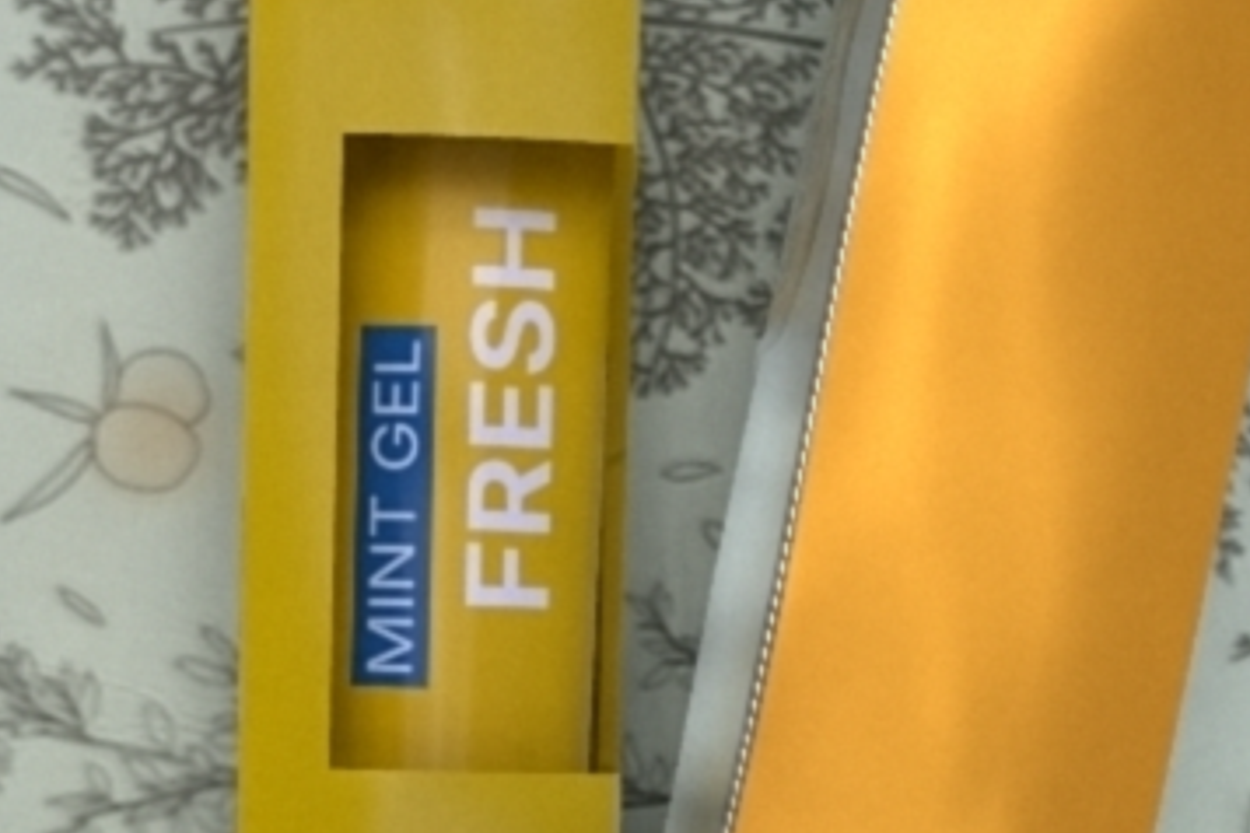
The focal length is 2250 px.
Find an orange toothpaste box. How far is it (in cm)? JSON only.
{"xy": [992, 775], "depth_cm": 19.0}
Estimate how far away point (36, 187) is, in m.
0.236
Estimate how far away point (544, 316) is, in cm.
21.5
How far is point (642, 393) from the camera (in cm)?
23.9
